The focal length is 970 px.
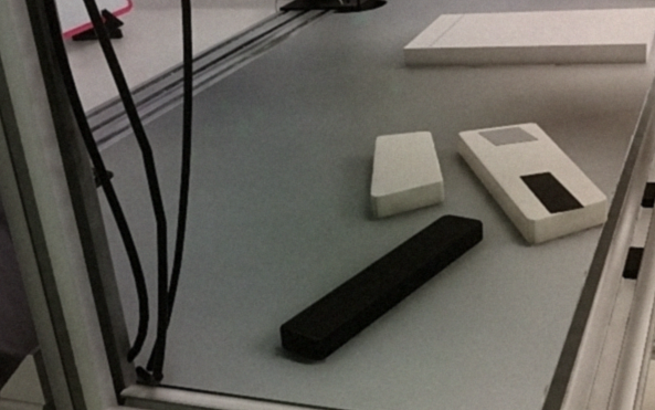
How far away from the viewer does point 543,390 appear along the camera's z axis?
0.430 metres

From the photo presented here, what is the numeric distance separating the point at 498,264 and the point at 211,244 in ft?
0.611

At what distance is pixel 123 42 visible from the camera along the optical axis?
1.316 metres

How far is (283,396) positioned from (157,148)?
0.416 m

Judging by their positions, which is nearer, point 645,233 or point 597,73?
point 645,233

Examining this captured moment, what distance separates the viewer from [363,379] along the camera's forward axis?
45.5cm

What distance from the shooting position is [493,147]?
68.4 cm

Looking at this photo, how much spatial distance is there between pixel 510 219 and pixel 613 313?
11.6cm

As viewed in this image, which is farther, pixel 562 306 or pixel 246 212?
pixel 246 212

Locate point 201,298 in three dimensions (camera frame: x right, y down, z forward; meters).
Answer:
(-0.072, 0.054, 0.552)

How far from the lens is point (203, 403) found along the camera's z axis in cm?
45.1

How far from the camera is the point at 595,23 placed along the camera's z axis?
0.984 m

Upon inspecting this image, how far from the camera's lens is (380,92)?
2.980ft

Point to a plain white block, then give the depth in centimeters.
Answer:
(420, 180), 64.0 centimeters

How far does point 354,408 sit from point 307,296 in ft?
0.379

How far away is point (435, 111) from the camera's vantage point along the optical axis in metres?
0.835

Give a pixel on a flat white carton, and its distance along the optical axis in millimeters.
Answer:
(511, 35), 974 millimeters

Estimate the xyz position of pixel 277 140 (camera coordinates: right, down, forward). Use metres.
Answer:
(-0.041, -0.053, 0.806)

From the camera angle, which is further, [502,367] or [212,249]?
[212,249]

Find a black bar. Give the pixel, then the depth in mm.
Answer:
[377, 285], 515 mm
